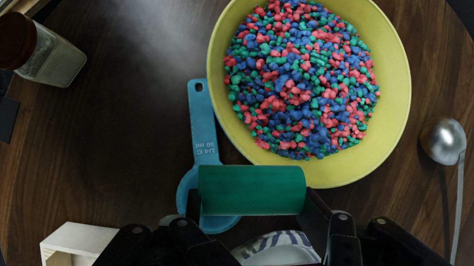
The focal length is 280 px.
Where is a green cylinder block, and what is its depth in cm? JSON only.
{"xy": [269, 192], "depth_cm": 14.9}
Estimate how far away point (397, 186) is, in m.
0.281
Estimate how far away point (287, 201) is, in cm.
15.0
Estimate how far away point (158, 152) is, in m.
0.274
